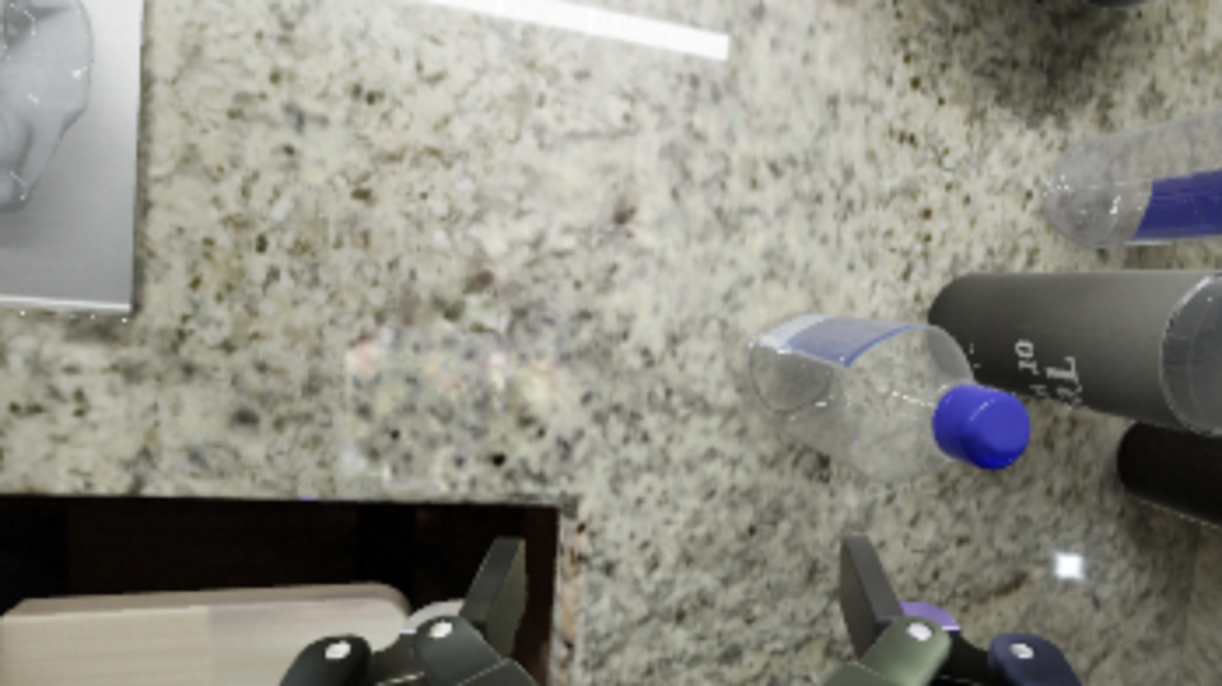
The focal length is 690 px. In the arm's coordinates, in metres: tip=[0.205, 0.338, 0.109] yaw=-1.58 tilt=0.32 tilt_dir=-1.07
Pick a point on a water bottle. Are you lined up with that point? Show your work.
Water bottle: at (796, 390)
Spot straight below the gripper: (589, 415)
Offset right in the picture ≈ 0.088 m
Offset up in the picture ≈ 0.024 m
Picture right, in the arm's axes = (cos(yaw), sin(yaw)) = (cos(-1.58), sin(-1.58)) = (-0.009, -1.000)
Picture up, in the arm's axes = (-sin(yaw), cos(yaw)) = (1.000, -0.009)
Move = offset right × picture right + offset up × picture up = 0.088 × (-0.009, -1.000) + 0.024 × (1.000, -0.009) = (0.023, -0.088) m
Target = tip + move = (0.205, 0.338) + (0.023, -0.088) = (0.228, 0.250) m
Distance to move = √(0.023² + (-0.088)²) = 0.091 m
Lined up (within 0.02 m)? 0.091 ≥ 0.02, so no
